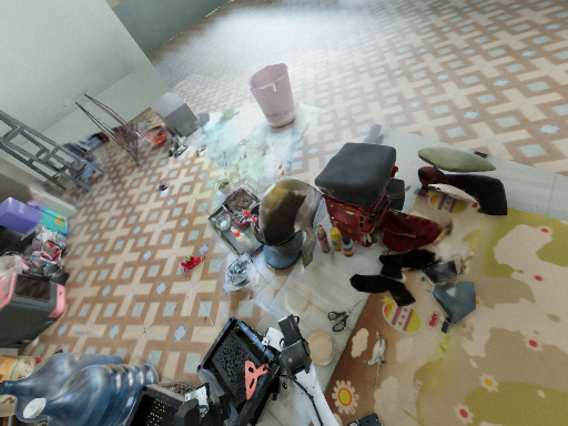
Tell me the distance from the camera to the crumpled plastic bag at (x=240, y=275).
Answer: About 126.3 cm
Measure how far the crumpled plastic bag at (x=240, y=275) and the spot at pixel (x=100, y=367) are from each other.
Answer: About 74.9 cm
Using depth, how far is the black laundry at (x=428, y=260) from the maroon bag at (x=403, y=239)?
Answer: About 15.3 cm
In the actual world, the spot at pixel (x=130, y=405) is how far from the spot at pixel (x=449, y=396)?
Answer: About 140.8 cm
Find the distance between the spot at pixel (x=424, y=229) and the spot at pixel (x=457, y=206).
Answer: About 29.5 cm
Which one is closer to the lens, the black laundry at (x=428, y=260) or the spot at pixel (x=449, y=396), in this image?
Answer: The spot at pixel (x=449, y=396)
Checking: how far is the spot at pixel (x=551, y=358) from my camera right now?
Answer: About 79.4 cm
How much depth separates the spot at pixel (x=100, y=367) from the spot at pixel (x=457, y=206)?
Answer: About 19.4 cm
